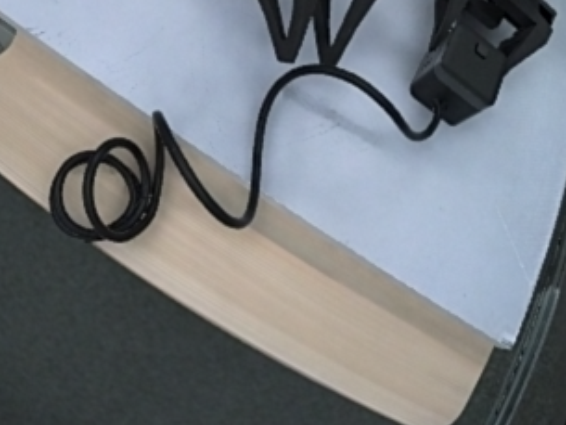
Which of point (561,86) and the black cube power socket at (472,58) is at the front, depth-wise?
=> black cube power socket at (472,58)
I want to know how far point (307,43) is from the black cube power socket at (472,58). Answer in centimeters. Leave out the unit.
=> 14.2
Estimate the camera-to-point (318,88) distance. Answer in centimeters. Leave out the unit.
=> 37.6
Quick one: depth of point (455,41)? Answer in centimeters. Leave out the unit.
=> 35.1
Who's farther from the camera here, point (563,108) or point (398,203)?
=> point (563,108)
